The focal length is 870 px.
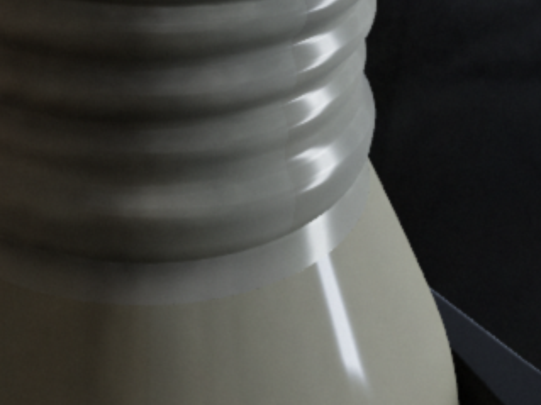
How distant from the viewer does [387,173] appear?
757 mm

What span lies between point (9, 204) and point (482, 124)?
2.449 feet

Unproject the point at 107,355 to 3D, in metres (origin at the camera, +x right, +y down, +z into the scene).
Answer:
(-0.011, 0.010, 0.058)

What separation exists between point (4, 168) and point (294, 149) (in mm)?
19

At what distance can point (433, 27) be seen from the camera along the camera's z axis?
2.454 ft

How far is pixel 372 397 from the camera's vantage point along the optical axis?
0.07 meters

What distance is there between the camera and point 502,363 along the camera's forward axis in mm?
89

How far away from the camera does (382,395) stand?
69mm

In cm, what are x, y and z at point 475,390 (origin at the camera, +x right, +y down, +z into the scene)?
(1.9, 1.7, 8.6)

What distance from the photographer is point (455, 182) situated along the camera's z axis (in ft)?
2.54

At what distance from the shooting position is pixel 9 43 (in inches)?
2.00

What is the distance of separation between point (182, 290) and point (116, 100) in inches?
0.57

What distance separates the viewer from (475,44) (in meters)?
0.76

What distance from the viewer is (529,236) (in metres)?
0.80

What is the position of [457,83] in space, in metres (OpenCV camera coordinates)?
(0.154, -0.101, 0.762)
